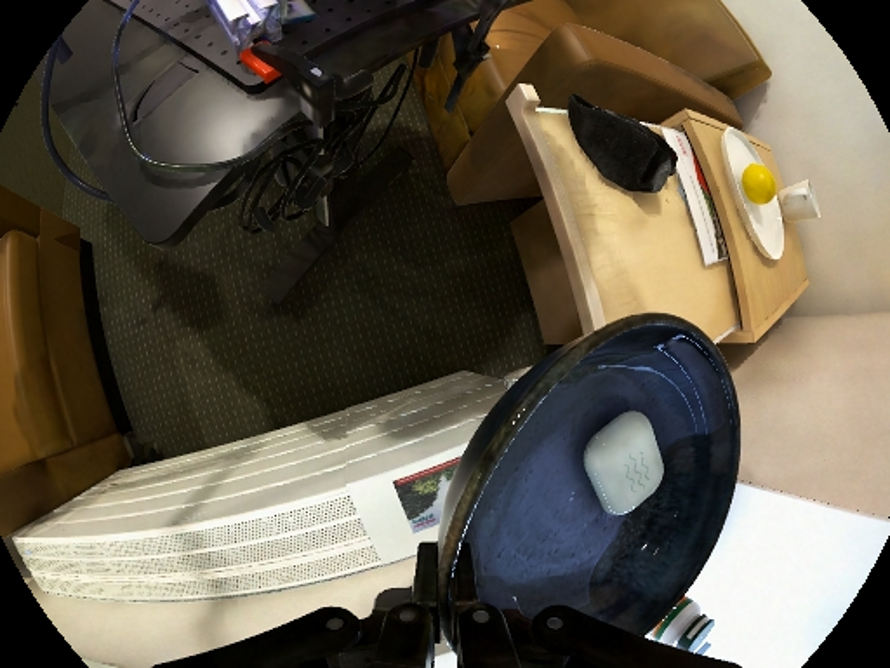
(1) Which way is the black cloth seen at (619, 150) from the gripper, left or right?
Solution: Right.
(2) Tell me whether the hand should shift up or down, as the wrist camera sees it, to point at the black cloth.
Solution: Up.
